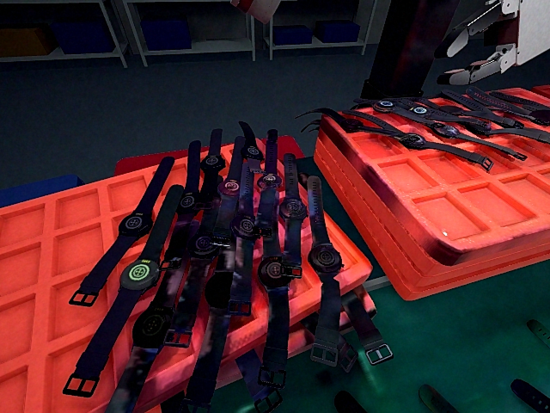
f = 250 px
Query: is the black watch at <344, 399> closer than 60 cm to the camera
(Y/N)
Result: Y
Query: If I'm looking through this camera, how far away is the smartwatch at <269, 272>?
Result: The camera depth at the smartwatch at <269, 272> is 29.1 cm.
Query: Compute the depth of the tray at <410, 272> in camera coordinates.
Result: The distance between the lens and the tray at <410, 272> is 30.8 cm.
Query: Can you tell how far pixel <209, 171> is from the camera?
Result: The camera sees pixel <209, 171> at a depth of 40.9 cm.
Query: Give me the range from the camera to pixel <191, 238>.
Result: The photo places pixel <191, 238> at a depth of 31.4 cm.
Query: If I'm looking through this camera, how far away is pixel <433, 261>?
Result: Pixel <433, 261> sits 27.5 cm from the camera.
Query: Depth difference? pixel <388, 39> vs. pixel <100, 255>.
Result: Taking pixel <100, 255> as the reference, pixel <388, 39> is farther away by 38.9 cm.
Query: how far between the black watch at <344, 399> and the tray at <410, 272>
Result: The segment joining the black watch at <344, 399> and the tray at <410, 272> has a length of 16.5 cm.
